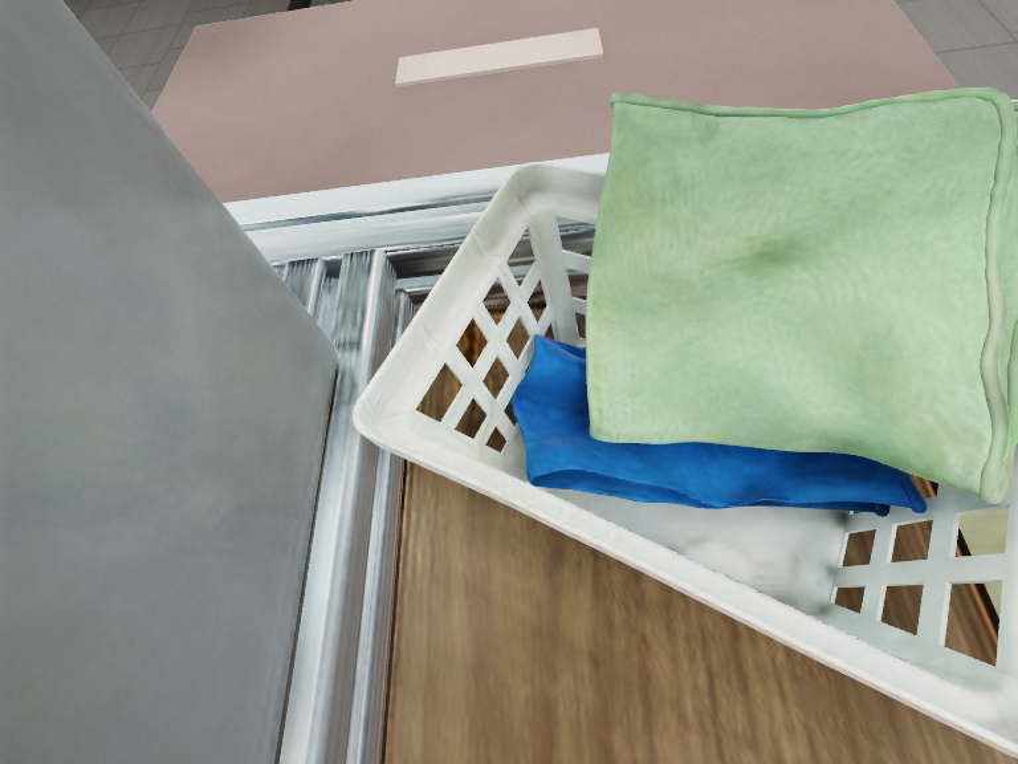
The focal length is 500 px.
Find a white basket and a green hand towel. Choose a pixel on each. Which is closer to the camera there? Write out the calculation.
White basket: pixel (731, 556), depth ≈ 15.1 cm
Green hand towel: pixel (748, 236), depth ≈ 12.6 cm
Depths: 12.6 < 15.1
Answer: green hand towel
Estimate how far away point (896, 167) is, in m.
0.115
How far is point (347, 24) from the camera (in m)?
0.604
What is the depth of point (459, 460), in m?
0.121
